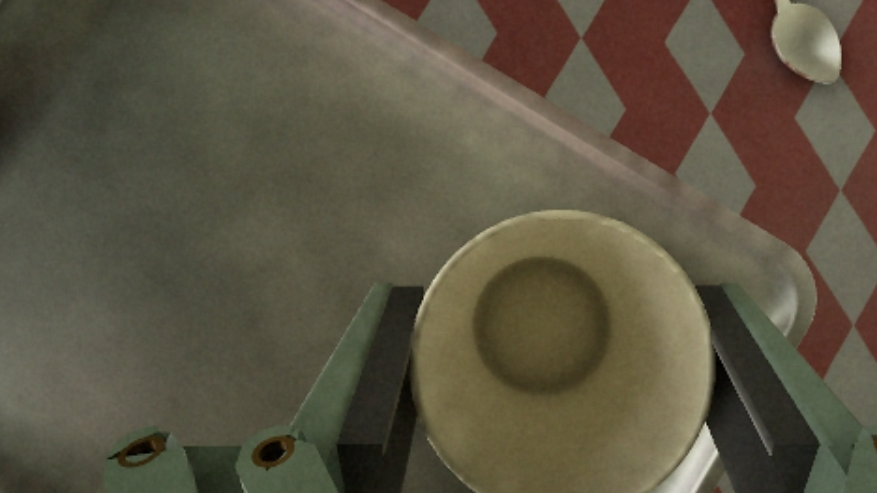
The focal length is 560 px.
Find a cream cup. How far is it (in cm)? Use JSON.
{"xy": [549, 368], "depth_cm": 20.6}
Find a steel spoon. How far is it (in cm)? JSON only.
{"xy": [817, 53], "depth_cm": 33.0}
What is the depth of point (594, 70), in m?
0.338
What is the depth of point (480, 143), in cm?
23.1
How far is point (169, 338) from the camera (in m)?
0.227
